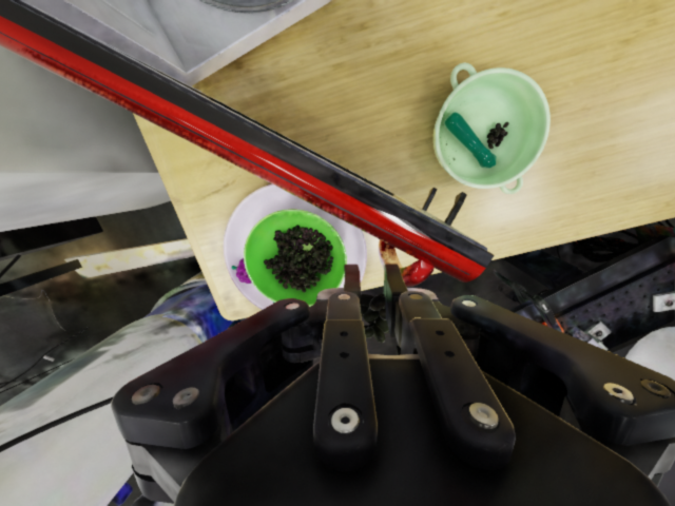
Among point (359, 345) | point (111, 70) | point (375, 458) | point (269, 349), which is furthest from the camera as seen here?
point (111, 70)

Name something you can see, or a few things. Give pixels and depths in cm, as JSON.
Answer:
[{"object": "green pot", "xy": [487, 110], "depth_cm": 42.7}, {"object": "bright green bowl", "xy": [255, 241], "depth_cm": 46.0}, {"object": "dark green toy", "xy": [459, 123], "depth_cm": 41.2}]

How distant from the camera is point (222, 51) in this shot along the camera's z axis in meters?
0.38

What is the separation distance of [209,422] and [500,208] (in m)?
0.52

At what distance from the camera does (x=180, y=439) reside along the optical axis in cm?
6.0

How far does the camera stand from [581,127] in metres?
0.43

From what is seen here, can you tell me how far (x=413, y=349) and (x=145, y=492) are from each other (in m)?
0.07

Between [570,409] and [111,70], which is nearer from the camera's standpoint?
[570,409]

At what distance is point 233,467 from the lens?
5.2cm

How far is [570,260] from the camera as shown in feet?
4.27

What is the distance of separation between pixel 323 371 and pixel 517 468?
0.04 m

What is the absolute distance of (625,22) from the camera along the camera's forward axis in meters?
0.39

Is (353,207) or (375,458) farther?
(353,207)

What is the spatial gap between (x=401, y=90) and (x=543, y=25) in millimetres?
213

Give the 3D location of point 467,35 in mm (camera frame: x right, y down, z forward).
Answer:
(191, -315, 405)

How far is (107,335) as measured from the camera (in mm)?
1595

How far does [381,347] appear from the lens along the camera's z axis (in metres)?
1.50

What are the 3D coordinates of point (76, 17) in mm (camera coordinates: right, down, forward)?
(-218, -198, 250)
